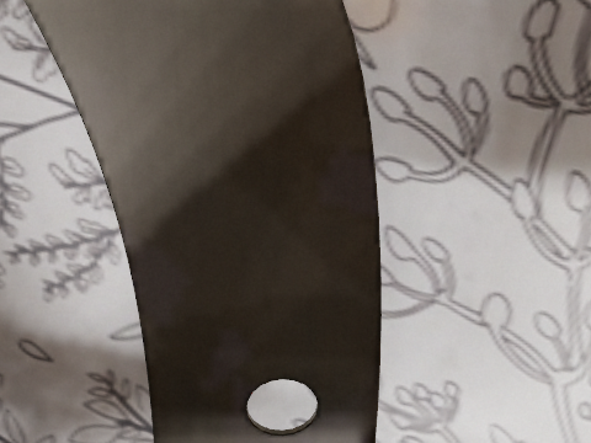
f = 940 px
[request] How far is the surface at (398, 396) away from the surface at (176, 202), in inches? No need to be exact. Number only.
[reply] 3
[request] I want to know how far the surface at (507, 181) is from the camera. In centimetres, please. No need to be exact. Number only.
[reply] 12
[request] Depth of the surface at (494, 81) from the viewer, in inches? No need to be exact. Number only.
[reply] 5
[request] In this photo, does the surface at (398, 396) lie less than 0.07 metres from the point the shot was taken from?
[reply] nope
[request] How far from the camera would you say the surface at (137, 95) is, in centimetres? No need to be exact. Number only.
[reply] 7
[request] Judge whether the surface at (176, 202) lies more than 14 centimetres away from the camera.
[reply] nope
